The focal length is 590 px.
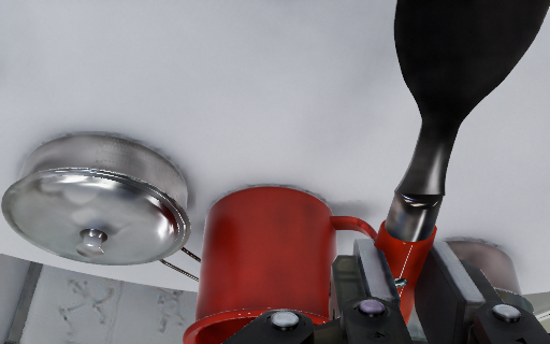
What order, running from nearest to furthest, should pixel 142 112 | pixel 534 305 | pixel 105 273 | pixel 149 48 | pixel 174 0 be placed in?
pixel 174 0 < pixel 149 48 < pixel 142 112 < pixel 105 273 < pixel 534 305

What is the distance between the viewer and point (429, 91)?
0.115 m

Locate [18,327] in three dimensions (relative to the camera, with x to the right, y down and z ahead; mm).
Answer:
(-434, 263, 1005)

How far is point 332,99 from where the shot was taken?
28.2cm

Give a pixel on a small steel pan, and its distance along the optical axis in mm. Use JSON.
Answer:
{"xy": [92, 154], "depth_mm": 291}

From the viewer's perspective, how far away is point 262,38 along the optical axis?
252mm

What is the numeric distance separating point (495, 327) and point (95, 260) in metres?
0.270

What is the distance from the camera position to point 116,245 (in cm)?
32.5

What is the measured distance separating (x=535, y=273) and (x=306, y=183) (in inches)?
7.90

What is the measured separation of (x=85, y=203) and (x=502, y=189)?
0.229 metres

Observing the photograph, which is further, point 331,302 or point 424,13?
point 331,302

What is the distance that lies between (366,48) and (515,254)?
0.219 m

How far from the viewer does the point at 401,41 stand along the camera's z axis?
107 mm

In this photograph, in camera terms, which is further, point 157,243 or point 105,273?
point 105,273

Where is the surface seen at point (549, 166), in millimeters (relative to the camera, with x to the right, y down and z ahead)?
(149, -3, 323)

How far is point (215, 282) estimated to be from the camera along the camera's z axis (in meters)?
0.311

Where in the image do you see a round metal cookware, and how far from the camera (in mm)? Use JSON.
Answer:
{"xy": [93, 203], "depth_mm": 294}

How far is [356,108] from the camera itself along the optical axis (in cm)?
28.7

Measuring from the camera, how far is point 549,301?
145.4 centimetres
